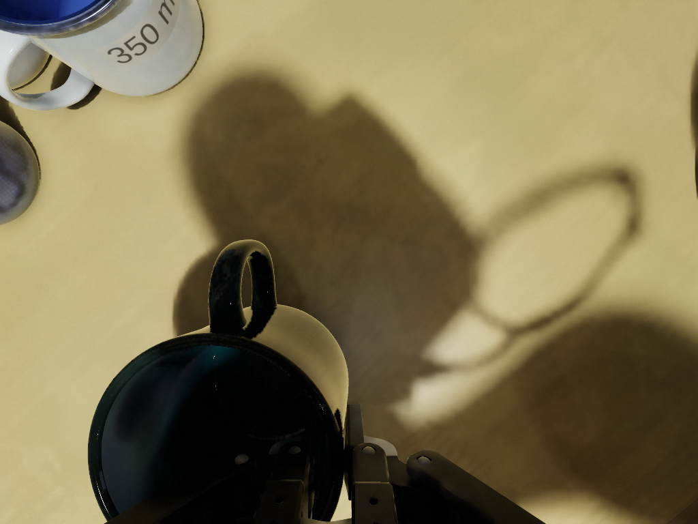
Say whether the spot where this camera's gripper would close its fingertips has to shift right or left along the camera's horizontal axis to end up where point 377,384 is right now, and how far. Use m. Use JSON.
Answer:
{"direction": "right", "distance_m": 0.027}

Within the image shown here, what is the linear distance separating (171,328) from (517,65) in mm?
309

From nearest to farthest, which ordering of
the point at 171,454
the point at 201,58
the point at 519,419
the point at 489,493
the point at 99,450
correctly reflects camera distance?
the point at 489,493, the point at 99,450, the point at 171,454, the point at 201,58, the point at 519,419

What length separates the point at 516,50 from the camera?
251 mm

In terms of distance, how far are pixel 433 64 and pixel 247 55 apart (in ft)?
0.424

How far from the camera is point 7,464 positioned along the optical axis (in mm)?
260

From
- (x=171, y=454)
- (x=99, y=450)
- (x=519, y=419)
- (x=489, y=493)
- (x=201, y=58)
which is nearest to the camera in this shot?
(x=489, y=493)

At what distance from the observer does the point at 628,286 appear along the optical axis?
26.4cm

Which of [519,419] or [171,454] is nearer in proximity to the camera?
[171,454]

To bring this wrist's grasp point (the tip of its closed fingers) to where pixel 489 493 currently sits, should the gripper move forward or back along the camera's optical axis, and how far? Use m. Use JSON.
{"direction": "back", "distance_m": 0.067}

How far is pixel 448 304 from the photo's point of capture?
261 millimetres

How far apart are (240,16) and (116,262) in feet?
0.625

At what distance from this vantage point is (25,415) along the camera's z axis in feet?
0.847

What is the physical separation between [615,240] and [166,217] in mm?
324

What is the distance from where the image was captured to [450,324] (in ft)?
0.861

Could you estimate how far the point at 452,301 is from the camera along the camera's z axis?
261 millimetres

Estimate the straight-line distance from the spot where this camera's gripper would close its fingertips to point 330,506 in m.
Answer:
0.037

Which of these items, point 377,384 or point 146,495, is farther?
point 377,384

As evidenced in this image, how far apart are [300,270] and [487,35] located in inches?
8.29

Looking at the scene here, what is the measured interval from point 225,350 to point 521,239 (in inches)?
8.63

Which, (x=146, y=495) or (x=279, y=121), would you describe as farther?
(x=279, y=121)

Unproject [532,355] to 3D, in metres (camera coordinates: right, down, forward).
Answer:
(0.136, 0.069, 0.266)

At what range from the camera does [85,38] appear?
0.175 meters

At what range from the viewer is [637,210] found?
261mm

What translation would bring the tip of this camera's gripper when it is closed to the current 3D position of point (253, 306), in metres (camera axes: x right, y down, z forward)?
(-0.050, -0.052, 0.037)

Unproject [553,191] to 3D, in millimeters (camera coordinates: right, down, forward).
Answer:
(147, -51, 258)

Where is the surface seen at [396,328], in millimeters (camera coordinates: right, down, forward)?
(35, 49, 262)
